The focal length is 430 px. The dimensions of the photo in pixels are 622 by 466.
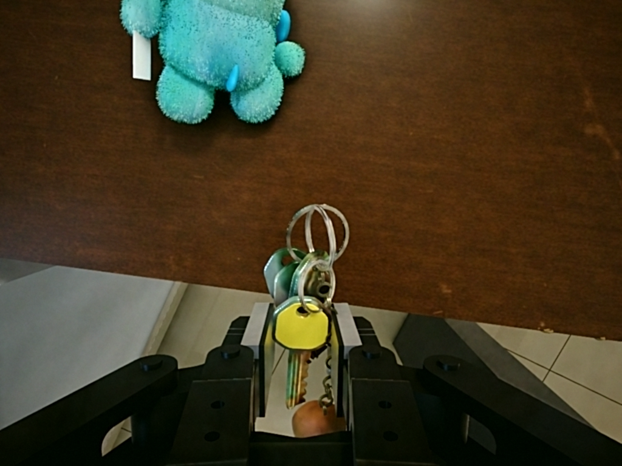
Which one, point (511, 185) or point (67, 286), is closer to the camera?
point (511, 185)

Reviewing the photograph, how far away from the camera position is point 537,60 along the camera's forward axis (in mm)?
240

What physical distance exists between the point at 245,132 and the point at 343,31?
7.9 centimetres

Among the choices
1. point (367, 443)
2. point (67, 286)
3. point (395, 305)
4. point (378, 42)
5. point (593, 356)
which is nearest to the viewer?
point (367, 443)

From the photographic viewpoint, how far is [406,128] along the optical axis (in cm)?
24.5

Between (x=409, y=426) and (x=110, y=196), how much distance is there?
22.8cm

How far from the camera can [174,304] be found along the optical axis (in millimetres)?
964

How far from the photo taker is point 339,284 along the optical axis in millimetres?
257

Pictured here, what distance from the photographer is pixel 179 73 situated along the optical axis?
0.674ft

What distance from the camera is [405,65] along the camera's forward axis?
0.788 ft

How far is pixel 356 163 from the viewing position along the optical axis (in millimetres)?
247

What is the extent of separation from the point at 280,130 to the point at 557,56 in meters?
0.162

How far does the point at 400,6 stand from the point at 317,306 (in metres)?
0.186

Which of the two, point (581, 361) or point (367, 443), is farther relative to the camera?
point (581, 361)

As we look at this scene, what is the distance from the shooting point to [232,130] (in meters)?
0.245

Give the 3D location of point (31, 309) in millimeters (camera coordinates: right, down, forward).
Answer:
(-236, 65, 359)

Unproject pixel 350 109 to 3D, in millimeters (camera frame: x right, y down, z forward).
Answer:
(23, -71, 243)
